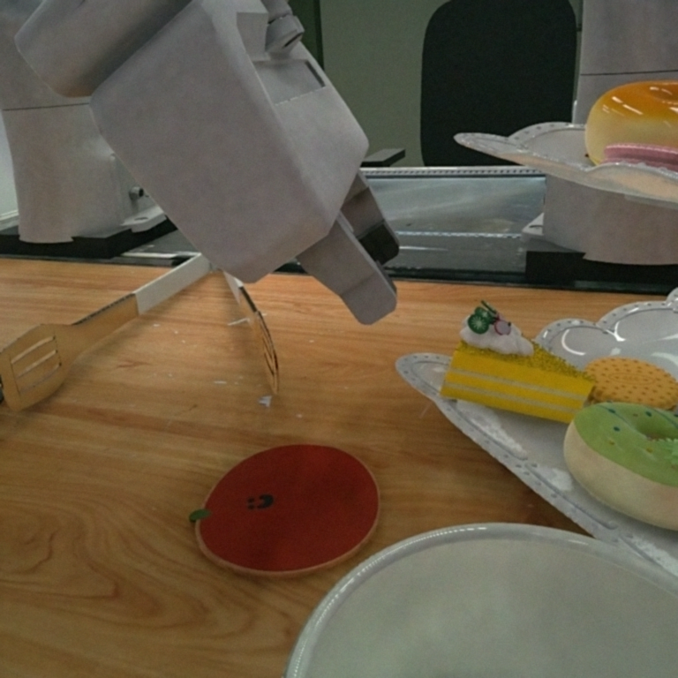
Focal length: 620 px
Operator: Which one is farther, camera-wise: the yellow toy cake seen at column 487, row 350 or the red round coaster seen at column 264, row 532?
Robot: yellow toy cake
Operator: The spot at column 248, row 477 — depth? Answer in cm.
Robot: 29.1
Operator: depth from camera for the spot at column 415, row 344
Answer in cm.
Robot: 42.5
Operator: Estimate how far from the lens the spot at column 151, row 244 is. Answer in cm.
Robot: 73.6
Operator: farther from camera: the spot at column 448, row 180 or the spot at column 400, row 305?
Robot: spot at column 448, row 180
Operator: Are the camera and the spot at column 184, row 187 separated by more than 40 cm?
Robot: No.
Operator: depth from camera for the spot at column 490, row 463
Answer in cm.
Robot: 29.5
